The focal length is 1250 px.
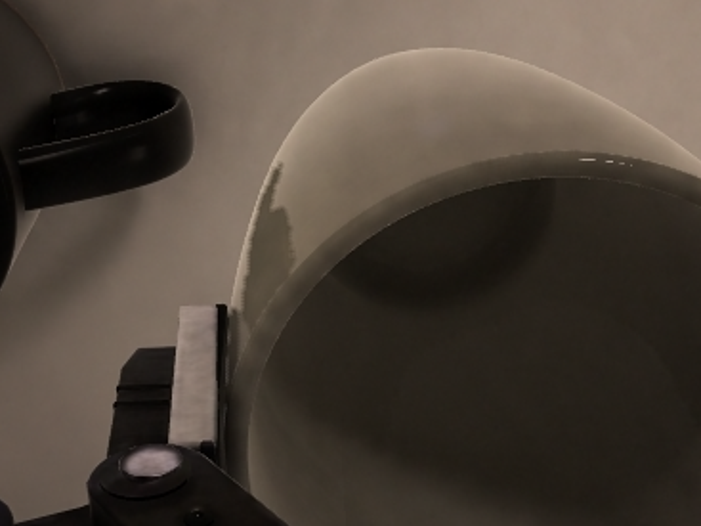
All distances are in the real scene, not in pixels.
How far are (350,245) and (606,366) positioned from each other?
0.08 meters

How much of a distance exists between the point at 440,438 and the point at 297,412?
0.03 metres

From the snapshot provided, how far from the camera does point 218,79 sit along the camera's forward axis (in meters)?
0.38

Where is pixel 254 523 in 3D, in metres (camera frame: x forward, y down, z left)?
(0.107, 0.022, 0.008)

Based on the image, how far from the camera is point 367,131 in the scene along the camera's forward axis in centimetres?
15.1

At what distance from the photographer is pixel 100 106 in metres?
0.36

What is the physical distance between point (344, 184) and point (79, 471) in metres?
0.31

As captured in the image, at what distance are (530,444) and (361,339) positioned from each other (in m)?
0.04

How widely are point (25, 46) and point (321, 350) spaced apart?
18.0 cm

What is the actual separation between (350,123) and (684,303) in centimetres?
5.9

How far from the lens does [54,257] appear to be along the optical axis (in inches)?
15.49

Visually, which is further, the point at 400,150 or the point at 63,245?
the point at 63,245

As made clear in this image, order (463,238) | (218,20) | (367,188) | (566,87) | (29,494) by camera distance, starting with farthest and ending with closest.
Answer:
(29,494), (218,20), (463,238), (566,87), (367,188)

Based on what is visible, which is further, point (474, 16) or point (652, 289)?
point (474, 16)

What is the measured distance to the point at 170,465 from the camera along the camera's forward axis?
0.12 m

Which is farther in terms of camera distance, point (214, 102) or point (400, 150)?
point (214, 102)

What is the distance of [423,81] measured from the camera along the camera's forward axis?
0.16 meters

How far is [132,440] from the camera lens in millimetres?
132

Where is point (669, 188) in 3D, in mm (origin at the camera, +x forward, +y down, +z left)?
(130, -8, -32)

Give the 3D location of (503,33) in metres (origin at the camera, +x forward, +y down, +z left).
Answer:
(0.379, -0.069, -0.046)

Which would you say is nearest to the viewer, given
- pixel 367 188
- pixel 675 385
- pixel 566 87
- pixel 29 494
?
pixel 367 188

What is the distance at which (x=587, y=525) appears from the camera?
18.0 centimetres

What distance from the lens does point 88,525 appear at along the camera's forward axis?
0.12 meters
